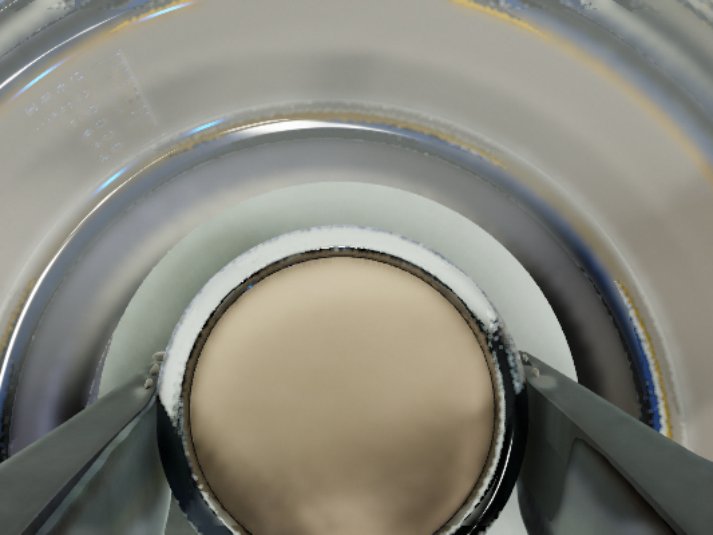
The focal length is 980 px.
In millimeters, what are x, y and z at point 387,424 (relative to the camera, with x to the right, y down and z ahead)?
(4, 18, 115)

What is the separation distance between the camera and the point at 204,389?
11.7cm

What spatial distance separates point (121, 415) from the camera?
11.3cm

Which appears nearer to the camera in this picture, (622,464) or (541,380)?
(622,464)

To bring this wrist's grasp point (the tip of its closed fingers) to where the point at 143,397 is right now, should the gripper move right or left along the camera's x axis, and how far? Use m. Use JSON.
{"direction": "left", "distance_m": 0.023}

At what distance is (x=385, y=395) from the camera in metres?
0.12

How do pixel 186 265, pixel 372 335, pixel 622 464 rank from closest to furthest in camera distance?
pixel 622 464 → pixel 372 335 → pixel 186 265

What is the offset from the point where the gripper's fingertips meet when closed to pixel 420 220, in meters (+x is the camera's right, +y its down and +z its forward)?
(0.012, -0.025, 0.013)

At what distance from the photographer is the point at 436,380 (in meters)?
0.12

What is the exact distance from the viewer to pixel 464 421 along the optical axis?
11.7 cm

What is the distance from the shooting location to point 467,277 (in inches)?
4.82

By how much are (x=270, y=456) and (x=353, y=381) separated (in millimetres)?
13

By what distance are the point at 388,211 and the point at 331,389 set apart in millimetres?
42

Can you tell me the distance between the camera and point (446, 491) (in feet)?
0.38

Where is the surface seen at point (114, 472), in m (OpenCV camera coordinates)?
(-0.026, 0.022, 0.103)

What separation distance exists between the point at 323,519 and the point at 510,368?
29 millimetres

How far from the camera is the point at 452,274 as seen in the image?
12.1 centimetres

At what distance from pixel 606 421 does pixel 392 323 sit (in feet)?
0.09

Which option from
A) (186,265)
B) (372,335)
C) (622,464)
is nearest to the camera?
(622,464)

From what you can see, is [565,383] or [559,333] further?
[559,333]

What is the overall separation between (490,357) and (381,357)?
0.53 inches

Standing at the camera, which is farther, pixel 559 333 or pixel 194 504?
pixel 559 333

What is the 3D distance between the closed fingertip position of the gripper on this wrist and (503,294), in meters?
0.03

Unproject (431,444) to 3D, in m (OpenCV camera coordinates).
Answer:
(0.009, 0.021, 0.115)

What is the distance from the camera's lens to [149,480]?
116 millimetres

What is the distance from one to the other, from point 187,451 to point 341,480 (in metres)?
0.02
